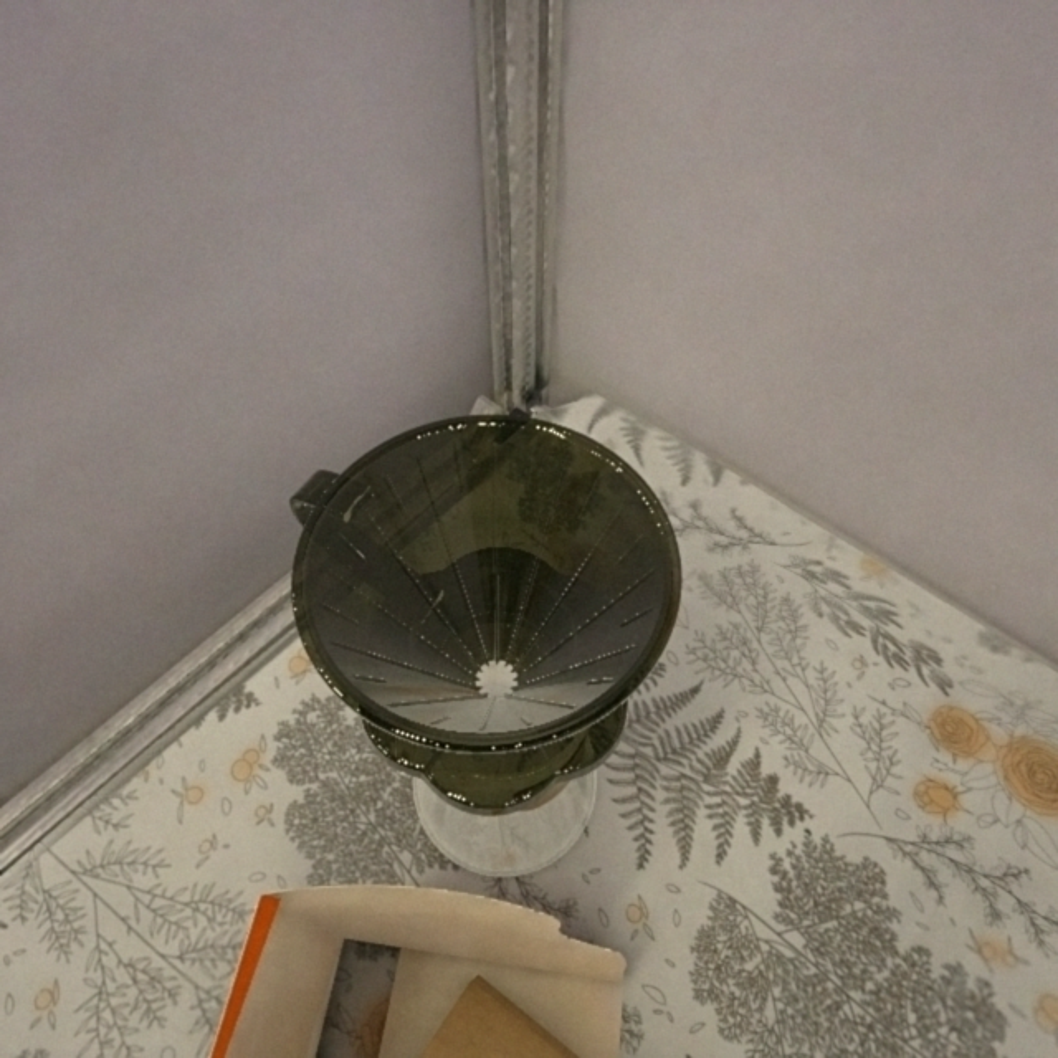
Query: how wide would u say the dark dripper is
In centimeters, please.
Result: 10.2 cm
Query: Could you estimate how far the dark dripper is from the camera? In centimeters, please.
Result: I'd say 25.5 cm.
